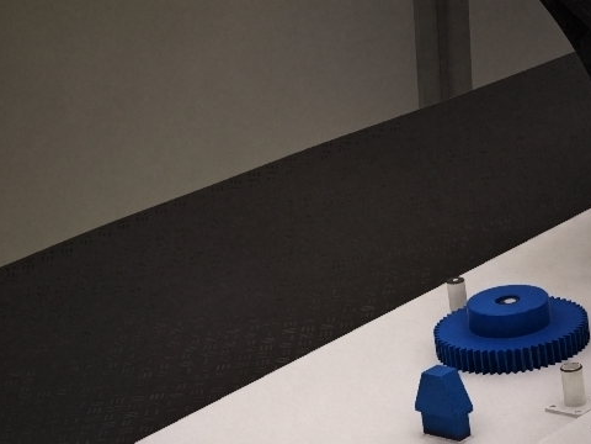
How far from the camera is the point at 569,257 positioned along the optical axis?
4.159 ft

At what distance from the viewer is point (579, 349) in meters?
1.159

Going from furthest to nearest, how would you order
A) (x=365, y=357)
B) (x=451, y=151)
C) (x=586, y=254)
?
(x=451, y=151) → (x=586, y=254) → (x=365, y=357)

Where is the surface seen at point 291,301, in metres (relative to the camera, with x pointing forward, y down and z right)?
(1.283, 0.035, -0.002)

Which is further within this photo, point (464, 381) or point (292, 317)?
point (292, 317)

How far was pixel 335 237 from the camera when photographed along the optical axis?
1.359 metres

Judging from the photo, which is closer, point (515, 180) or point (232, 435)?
point (232, 435)

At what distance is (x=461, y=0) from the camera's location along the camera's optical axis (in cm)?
254.1

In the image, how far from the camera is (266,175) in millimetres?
1461

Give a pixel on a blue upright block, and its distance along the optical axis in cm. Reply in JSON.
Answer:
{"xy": [441, 386], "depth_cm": 108.6}

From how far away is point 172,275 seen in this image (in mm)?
1340

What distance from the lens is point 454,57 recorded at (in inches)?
100.53

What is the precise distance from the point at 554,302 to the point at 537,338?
3.9 cm

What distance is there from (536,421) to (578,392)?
0.063 feet

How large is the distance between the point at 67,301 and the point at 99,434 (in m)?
0.170

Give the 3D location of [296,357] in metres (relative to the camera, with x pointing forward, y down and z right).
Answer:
(1.217, 0.056, 0.000)

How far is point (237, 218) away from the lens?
4.614 feet

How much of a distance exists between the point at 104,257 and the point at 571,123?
25.9 centimetres
